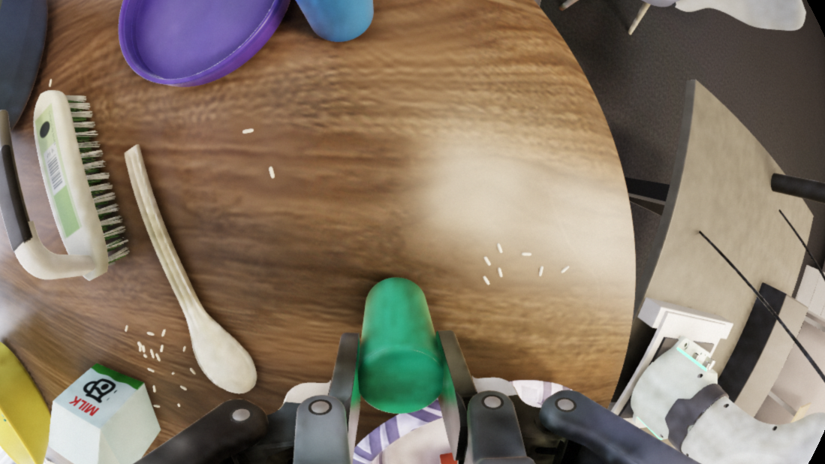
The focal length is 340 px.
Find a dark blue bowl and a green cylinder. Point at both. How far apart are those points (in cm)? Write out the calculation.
Dark blue bowl: pixel (24, 102), depth ~ 11.9 cm
Green cylinder: pixel (389, 325), depth ~ 11.0 cm
Gap in the image plane ~ 26.9 cm
Depth gap = 11.9 - 11.0 = 0.9 cm
Distance = sqrt(gap in the image plane**2 + depth gap**2) = sqrt(26.9**2 + 0.9**2) = 26.9 cm
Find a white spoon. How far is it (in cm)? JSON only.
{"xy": [210, 357], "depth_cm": 15.6}
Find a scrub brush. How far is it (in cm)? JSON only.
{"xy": [72, 202], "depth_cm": 11.6}
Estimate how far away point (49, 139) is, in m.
0.108
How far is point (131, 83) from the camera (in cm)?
13.2
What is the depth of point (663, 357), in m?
0.393
